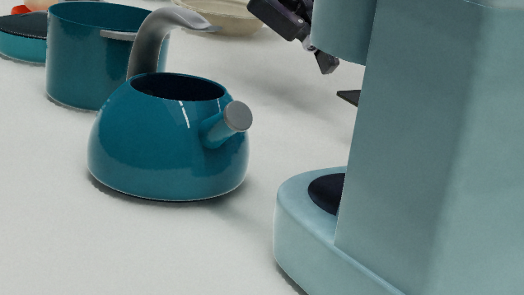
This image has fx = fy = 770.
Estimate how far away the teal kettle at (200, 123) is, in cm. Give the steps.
Physical span: about 10.4 cm
Opposite edges: (121, 84), (249, 148)
Span in pixels = sqrt((249 - 121)^2 + (148 - 84)^2) = 143 px
Depth = focal length * physical span / span in pixels = 770 * 10.4 / 143 = 56.0 cm
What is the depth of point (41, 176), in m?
0.547
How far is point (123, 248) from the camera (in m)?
0.470
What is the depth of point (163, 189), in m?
0.528
